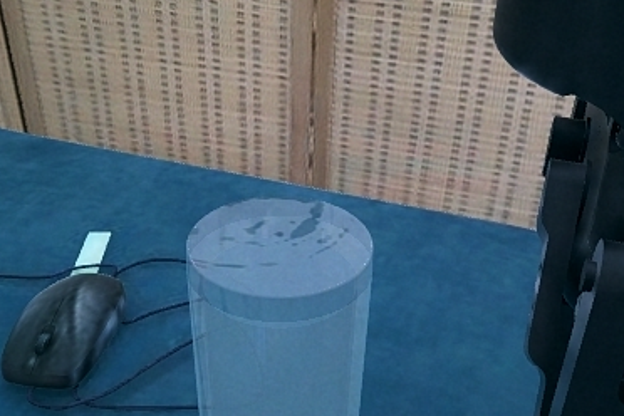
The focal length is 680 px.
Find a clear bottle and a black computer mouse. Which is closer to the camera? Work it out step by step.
Clear bottle: at (286, 376), depth ≈ 23.3 cm
Black computer mouse: at (51, 322), depth ≈ 43.6 cm
Depths: 23.3 < 43.6
Closer: clear bottle
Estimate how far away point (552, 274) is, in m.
0.142
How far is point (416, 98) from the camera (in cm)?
93.7
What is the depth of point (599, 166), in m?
0.132
